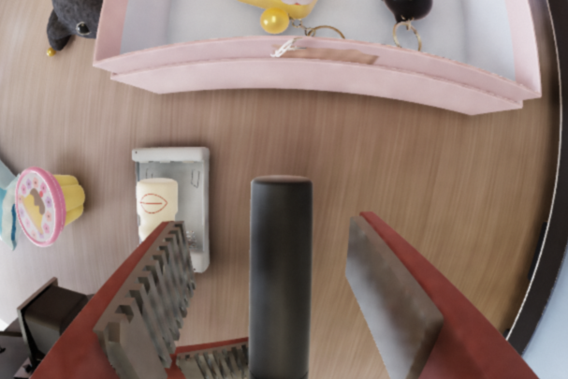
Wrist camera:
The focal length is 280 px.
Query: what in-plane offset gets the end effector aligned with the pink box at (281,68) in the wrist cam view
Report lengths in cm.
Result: right: 0.6, up: 5.5
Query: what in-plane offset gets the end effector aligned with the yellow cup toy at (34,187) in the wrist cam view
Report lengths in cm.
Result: left: 15.7, up: 0.5
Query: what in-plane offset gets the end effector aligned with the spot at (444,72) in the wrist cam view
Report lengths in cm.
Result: right: 7.0, up: 5.8
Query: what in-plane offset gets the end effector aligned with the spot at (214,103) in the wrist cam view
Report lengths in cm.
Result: left: 3.0, up: 4.2
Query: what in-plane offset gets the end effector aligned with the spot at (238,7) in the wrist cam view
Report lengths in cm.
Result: left: 1.6, up: 10.5
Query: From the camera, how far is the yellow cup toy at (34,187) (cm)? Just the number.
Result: 13.7
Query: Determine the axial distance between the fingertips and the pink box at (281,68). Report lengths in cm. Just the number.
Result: 5.8
